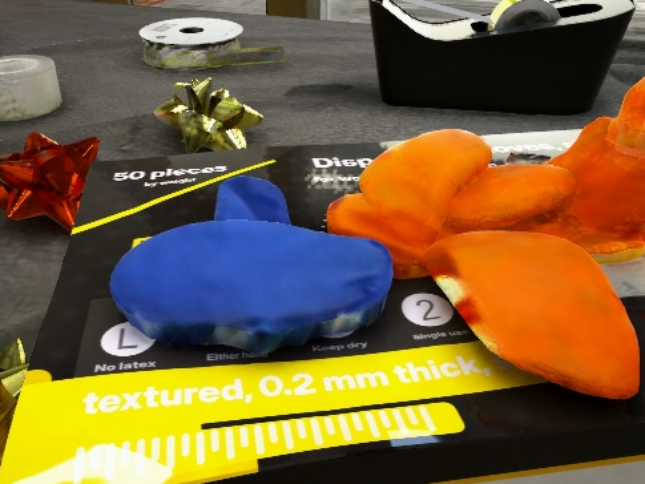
the red bow near (48, 176) depth from viewpoint	261 mm
the black tape dispenser near (503, 80) depth from viewpoint	386 mm
the gold bow near (217, 130) depth from viewpoint	331 mm
the clear tape roll near (25, 97) depth from viewpoint	374 mm
the white ribbon spool near (178, 48) depth from viewpoint	459 mm
